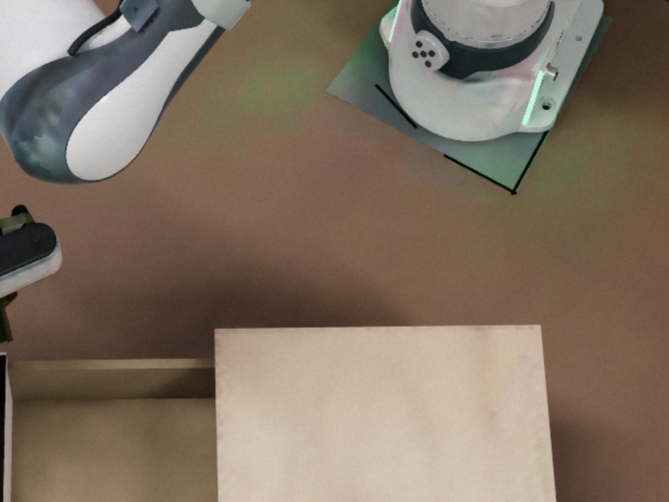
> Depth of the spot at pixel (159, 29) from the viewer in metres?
1.35 m
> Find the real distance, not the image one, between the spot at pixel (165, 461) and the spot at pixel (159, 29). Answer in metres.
0.51 m
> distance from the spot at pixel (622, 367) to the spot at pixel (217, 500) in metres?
0.41 m
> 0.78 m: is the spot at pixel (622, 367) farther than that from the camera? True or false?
True
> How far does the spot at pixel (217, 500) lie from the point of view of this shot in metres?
1.75 m
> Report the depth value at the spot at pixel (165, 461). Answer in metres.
1.76 m
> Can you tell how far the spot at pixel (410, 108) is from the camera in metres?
2.04 m
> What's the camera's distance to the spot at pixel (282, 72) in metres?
2.06 m
